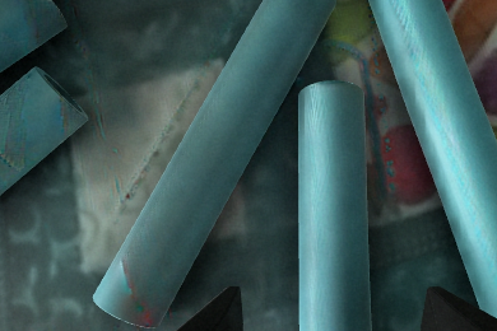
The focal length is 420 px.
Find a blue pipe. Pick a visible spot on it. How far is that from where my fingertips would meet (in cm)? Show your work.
Where the fingertips would meet: at (332, 308), depth ≈ 10.2 cm
Blue pipe: at (339, 266), depth ≈ 11.8 cm
Forward = object depth - fingertip depth = 11.8 - 10.2 = 1.6 cm
Right of the fingertips ≈ 0.3 cm
Down from the fingertips ≈ -0.8 cm
Straight-line distance = sqrt(forward^2 + right^2 + down^2) = sqrt(1.6^2 + 0.3^2 + (-0.8)^2) = 1.8 cm
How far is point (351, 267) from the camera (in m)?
0.118
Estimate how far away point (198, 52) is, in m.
0.149
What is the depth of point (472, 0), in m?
0.151
